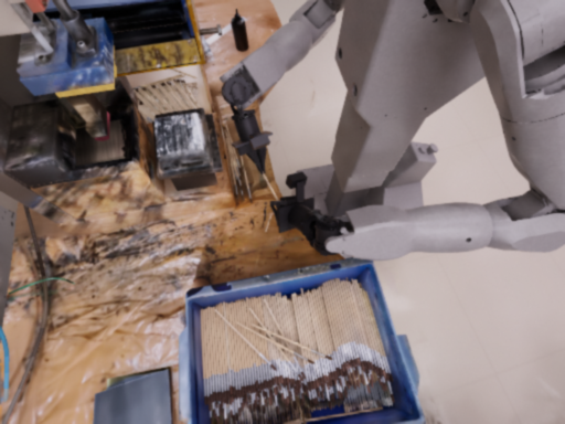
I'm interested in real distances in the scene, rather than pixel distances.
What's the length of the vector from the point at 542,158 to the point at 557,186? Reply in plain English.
I'd say 7.5 centimetres.
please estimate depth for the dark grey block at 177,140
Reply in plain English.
I'd estimate 73.7 centimetres.
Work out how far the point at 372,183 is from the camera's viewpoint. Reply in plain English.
It's about 115.0 centimetres away.
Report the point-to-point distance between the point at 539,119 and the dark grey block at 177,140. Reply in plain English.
68.7 centimetres or so.
